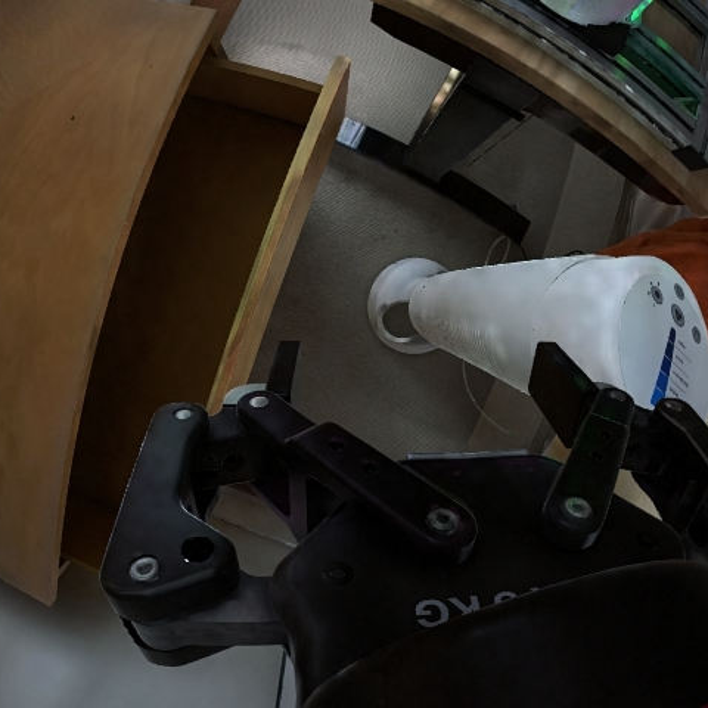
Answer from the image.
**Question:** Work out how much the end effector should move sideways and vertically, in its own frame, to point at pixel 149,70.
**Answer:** You'd move 22.6 centimetres to the left and 16.9 centimetres up.

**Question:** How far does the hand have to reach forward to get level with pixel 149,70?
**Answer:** Pixel 149,70: 33.2 centimetres.

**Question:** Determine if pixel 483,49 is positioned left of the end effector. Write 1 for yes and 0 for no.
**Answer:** 0

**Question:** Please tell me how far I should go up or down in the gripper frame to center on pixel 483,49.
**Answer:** In the end effector's frame, the vertical correction needed to align with pixel 483,49 is 19.6 centimetres up.

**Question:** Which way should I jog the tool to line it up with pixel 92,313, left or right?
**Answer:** Looks like left.

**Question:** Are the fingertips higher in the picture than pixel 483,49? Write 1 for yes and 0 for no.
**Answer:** 0.

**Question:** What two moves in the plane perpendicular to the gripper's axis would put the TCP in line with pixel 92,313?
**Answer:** The sideways and vertical offset from the gripper's axis to pixel 92,313 is 28.0 centimetres to the left and 8.0 centimetres down.

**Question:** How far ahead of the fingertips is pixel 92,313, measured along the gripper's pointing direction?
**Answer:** About 24.7 centimetres, forward only.

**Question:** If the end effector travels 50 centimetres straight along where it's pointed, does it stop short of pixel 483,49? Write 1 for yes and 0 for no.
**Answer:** 0

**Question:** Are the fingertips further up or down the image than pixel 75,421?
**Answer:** The fingertips are further up in the image.

